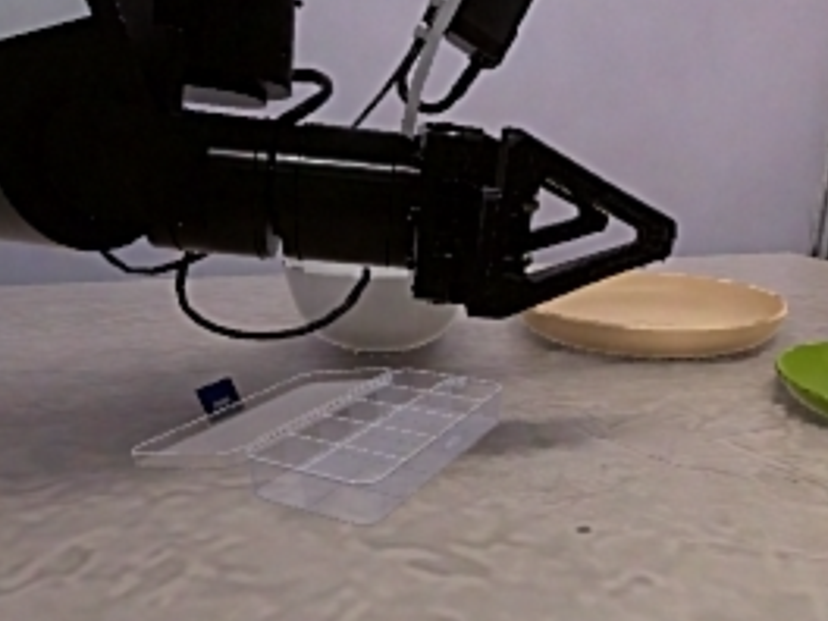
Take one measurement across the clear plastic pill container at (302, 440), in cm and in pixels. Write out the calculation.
Actual size ≈ 15.5 cm
Opposite edges: (134, 446), (470, 446)
Apparent size = 470 - 134 = 336 px
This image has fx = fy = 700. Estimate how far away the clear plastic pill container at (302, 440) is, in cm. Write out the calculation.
Depth = focal length × actual size / apparent size = 700 × 15.5 / 336 = 32.3 cm
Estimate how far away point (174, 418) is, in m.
0.37
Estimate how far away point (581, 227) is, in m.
0.36
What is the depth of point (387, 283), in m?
0.42
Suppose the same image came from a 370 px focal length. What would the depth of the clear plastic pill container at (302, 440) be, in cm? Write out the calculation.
Depth = focal length × actual size / apparent size = 370 × 15.5 / 336 = 17.1 cm
